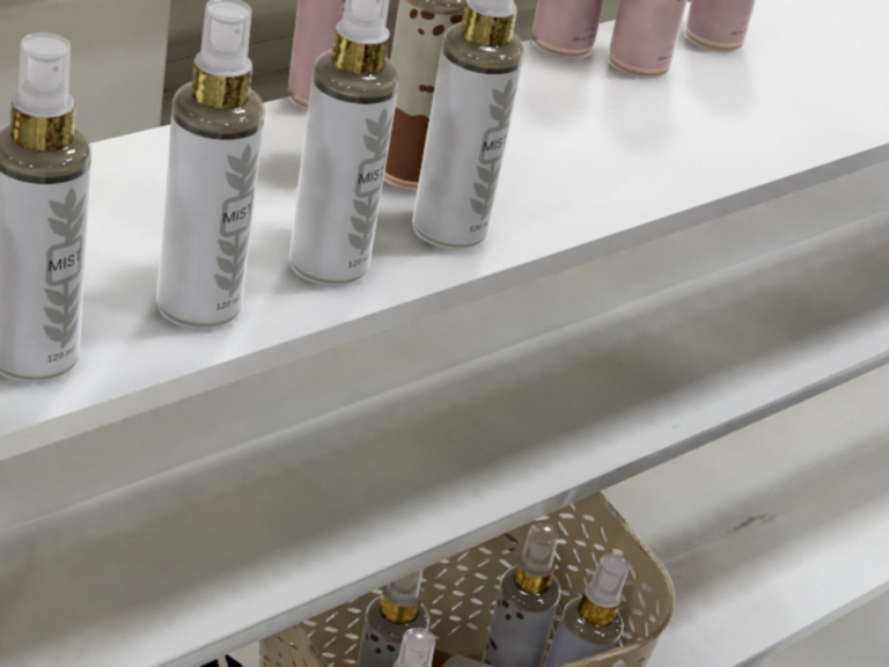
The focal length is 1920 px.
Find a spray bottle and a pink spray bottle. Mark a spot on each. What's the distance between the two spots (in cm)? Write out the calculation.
Spray bottle: at (519, 638), depth: about 132.0 cm
Pink spray bottle: at (659, 21), depth: about 120.6 cm
Gap in the image plane: about 41.6 cm
Depth gap = 132.0 - 120.6 = 11.4 cm
Total distance = sqrt(gap in the image plane^2 + depth gap^2) = sqrt(41.6^2 + 11.4^2) = 43.1 cm
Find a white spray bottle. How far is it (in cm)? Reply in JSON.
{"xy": [31, 280], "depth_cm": 84.0}
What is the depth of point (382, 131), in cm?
93.4
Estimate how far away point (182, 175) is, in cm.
88.2
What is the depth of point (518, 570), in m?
1.305
